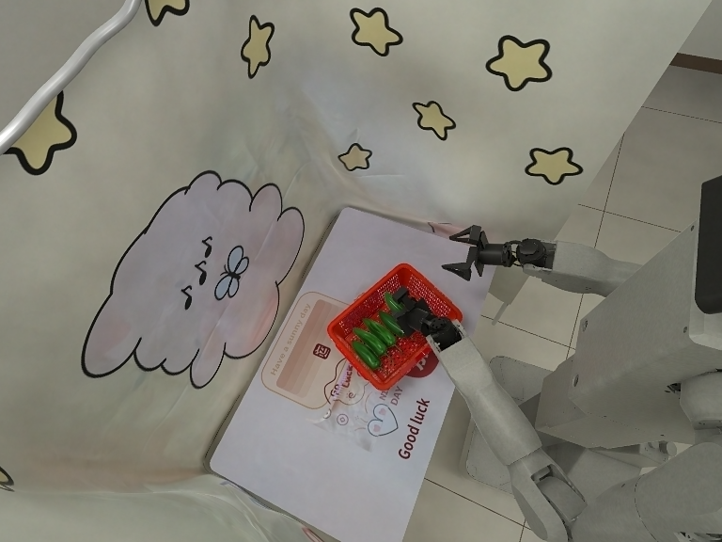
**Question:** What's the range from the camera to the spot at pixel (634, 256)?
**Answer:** 7.4 feet

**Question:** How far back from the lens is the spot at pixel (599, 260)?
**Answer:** 3.5 feet

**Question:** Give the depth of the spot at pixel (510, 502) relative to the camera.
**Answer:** 6.0 feet

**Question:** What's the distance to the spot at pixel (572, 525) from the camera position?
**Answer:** 2.8 feet

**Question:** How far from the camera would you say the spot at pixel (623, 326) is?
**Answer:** 2.4 feet

